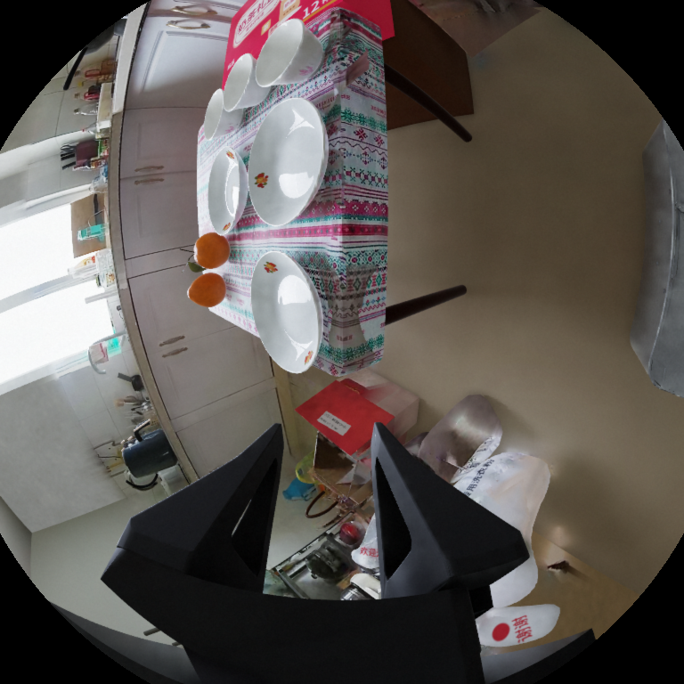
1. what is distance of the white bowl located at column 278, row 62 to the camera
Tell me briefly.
Estimated at 0.226 m.
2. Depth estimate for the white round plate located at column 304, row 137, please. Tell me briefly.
It's about 0.276 m away.
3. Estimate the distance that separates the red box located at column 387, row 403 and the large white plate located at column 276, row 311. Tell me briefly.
Looks like 0.624 m.
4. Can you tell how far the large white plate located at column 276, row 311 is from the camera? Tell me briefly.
Roughly 0.431 m.
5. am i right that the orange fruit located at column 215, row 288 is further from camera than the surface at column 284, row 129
yes
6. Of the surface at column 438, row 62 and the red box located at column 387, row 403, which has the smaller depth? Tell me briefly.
Pretty sure it's the surface at column 438, row 62.
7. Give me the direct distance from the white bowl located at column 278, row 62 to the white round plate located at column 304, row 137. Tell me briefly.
Roughly 0.146 m in a straight line.
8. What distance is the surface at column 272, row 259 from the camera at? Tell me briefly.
0.365 m, roughly.
